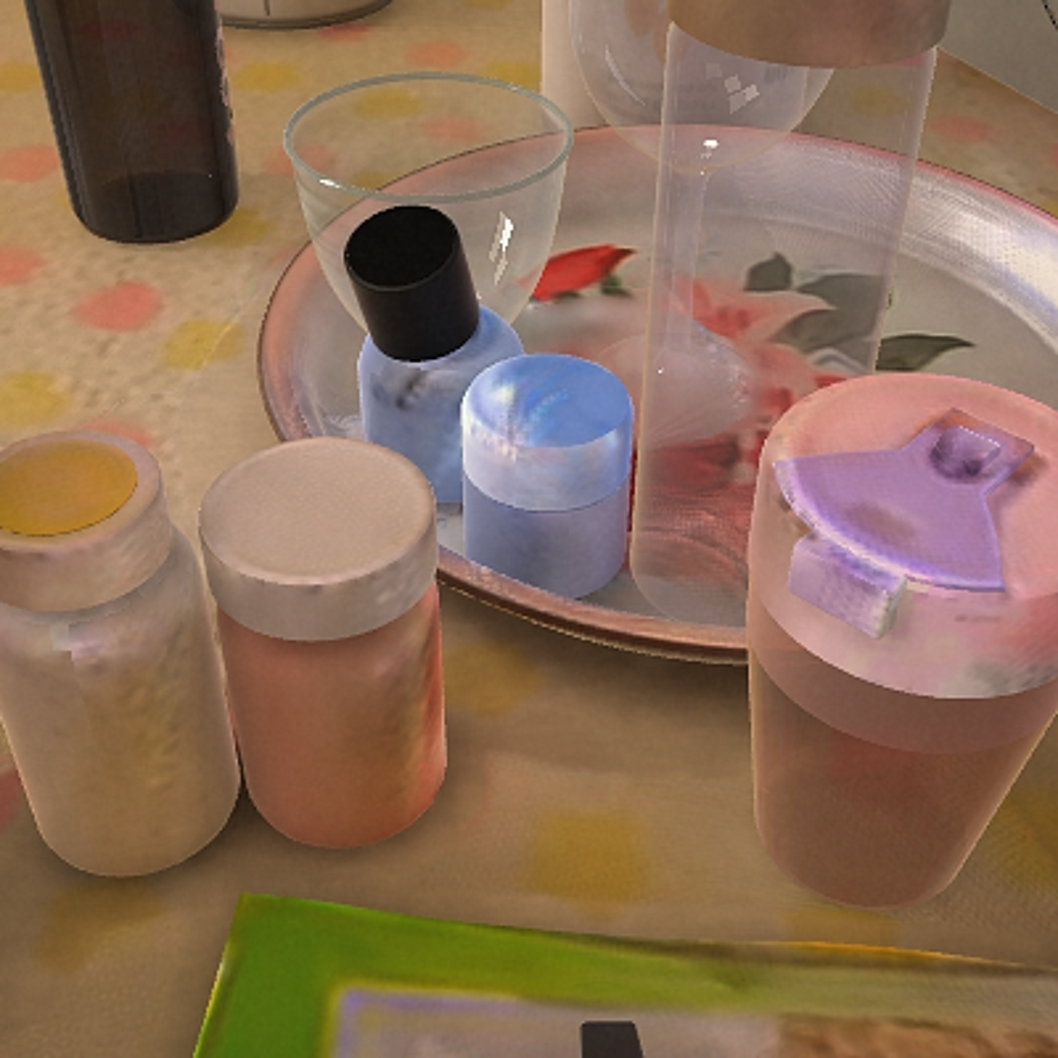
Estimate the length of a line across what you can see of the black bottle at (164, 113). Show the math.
Real size ≈ 6.8 cm
Edge pixels: (53, 127), (229, 105)
Size in pixels = √((229 − 53)² + (127 − 105)²) = 177 px
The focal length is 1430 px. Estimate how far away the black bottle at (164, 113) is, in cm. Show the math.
Distance = focal length × real size ÷ size in pixels = 1430 × 6.8 ÷ 177 = 54.9 cm
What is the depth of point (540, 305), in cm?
55.2
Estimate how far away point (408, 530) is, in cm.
31.3
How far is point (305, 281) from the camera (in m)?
0.510
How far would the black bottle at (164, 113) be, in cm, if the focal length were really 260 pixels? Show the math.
Distance = focal length × real size ÷ size in pixels = 260 × 6.8 ÷ 177 = 10.0 cm
